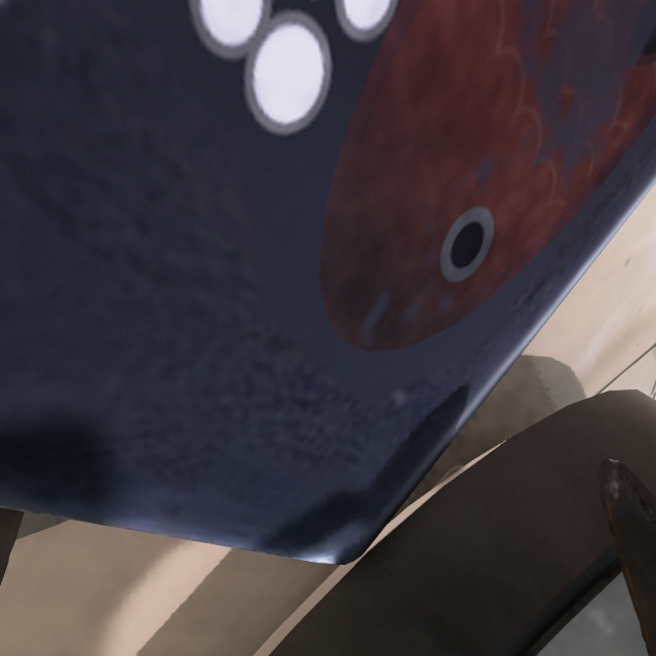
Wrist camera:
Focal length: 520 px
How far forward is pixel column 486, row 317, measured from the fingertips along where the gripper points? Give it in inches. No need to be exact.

1 inch.

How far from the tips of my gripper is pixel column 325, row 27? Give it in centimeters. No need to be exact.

6 centimeters.

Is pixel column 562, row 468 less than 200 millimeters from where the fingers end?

Yes.

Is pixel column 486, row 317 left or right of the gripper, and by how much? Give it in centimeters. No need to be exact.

4 centimeters to the right.

